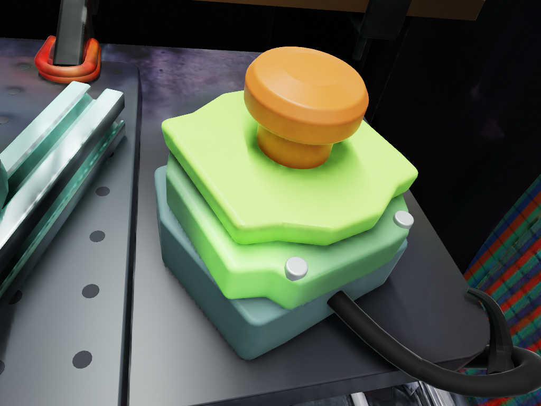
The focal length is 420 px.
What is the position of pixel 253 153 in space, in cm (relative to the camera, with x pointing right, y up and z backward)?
(-0.6, 1.7, -14.3)

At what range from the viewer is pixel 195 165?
0.14 m

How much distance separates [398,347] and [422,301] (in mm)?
40

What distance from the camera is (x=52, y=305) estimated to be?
0.14 metres

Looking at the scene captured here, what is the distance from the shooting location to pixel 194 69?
291 millimetres

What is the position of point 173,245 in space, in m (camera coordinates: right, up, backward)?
(-0.037, -0.016, -0.159)

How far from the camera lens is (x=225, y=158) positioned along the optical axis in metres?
0.14

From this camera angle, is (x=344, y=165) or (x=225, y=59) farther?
(x=225, y=59)

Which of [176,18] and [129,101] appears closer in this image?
[129,101]

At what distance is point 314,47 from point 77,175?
3.045ft

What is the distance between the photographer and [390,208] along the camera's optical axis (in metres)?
0.15

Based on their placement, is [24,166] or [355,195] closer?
[355,195]

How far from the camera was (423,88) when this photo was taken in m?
0.77

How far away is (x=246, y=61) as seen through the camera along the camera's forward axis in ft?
1.02

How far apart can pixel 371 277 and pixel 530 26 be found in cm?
59.4

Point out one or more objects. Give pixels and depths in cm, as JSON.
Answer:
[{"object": "stop button", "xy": [287, 223], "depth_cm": 12.5}]

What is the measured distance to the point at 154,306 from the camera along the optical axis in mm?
165
